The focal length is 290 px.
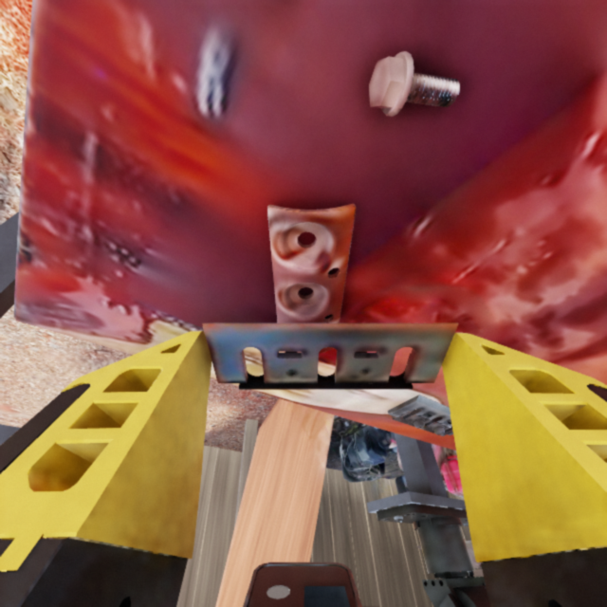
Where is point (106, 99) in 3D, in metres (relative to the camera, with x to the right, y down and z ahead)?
(-0.051, -0.052, 0.073)

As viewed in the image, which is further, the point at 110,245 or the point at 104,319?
the point at 104,319

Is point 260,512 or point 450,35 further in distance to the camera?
point 260,512

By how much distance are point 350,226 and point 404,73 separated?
0.142 feet

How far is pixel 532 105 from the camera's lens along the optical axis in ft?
0.255

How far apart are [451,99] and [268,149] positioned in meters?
0.049

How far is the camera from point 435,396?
0.657ft

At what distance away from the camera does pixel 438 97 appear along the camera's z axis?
0.229ft

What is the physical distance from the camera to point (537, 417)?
0.061 m

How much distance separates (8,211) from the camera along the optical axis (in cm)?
87.6

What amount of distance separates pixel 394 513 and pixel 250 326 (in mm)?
442

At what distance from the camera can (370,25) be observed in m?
0.065

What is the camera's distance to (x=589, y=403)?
0.065m

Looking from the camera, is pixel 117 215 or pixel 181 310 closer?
pixel 117 215

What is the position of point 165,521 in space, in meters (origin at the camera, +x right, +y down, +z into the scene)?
(-0.033, 0.051, 0.067)

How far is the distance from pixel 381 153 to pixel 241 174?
4.3cm

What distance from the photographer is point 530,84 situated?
7.4cm
